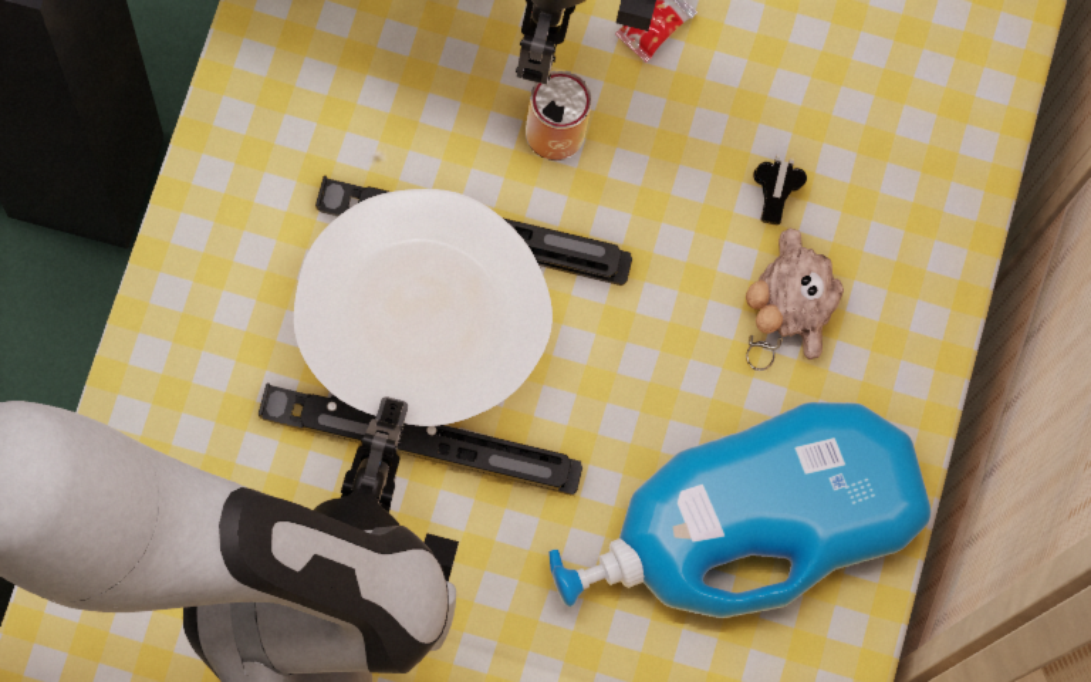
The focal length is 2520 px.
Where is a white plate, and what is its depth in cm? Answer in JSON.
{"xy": [388, 290], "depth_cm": 205.1}
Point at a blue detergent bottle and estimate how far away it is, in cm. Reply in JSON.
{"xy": [823, 471], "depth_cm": 202.0}
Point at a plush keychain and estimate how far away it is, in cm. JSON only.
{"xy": [804, 283], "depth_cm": 207.2}
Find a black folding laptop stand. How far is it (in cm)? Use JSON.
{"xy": [550, 473], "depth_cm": 205.2}
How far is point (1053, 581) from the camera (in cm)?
161.4
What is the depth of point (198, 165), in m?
2.12
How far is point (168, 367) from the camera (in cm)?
207.8
